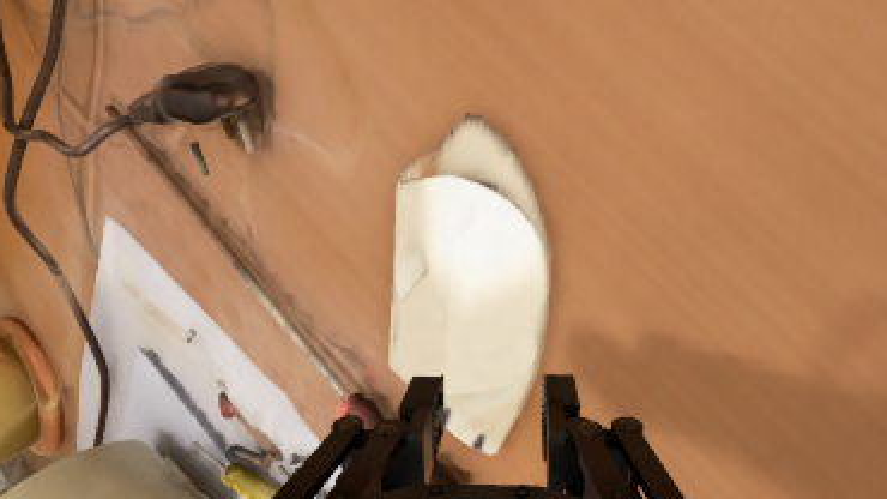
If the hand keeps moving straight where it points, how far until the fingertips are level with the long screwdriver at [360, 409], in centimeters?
10.8 cm along the approach axis.
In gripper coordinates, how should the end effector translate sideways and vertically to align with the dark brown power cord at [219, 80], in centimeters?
Aligning the claw with the dark brown power cord at [219, 80] in the gripper's own frame takes 13.3 cm left and 8.7 cm up.
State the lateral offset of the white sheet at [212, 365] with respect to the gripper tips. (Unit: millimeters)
Roughly 198 mm left for the white sheet at [212, 365].
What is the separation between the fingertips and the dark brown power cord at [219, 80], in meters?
roughly 0.206 m
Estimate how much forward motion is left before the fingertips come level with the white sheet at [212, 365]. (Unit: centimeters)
19.7 cm along the approach axis.
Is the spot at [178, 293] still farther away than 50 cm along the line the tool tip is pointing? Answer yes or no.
no
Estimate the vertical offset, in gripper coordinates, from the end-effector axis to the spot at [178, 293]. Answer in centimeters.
For the arm to point straight at the spot at [178, 293], its up/down shift in gripper coordinates is 4.8 cm down.
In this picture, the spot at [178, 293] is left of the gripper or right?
Confirmed: left.
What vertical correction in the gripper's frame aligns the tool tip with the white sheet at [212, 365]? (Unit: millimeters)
The gripper's vertical error to the white sheet at [212, 365], expressed in its own frame, is 95 mm down.
